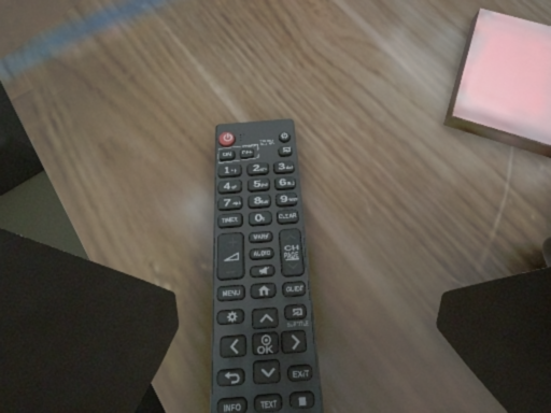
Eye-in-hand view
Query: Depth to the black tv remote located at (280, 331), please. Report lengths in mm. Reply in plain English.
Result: About 108 mm.
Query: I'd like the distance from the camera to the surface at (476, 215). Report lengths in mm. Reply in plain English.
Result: I'd say 140 mm.
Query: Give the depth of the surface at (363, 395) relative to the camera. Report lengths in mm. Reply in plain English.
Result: It's about 118 mm away.
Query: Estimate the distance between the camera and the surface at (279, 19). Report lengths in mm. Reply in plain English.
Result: Roughly 182 mm from the viewpoint.
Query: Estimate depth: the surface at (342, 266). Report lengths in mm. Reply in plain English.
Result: The depth is 134 mm.
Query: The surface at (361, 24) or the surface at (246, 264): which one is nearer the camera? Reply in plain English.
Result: Going with the surface at (246, 264).
